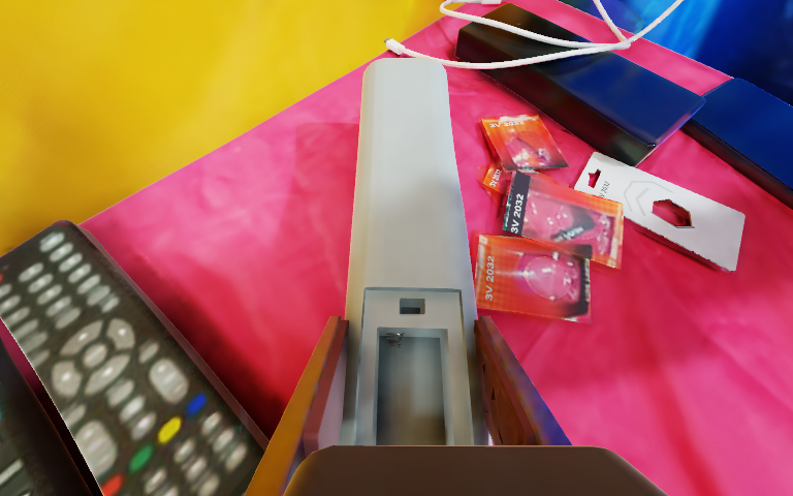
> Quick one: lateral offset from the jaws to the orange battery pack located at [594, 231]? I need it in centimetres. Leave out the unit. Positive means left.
-10.5
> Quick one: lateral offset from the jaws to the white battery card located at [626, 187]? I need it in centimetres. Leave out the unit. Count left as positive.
-14.0
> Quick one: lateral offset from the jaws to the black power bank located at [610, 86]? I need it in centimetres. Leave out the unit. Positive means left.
-14.0
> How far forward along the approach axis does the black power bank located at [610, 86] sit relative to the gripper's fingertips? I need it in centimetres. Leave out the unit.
13.7
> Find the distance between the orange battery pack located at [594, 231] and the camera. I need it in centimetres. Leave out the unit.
16.3
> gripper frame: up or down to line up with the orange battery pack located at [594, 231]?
up
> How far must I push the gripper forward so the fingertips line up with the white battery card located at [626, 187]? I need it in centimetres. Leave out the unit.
10.1
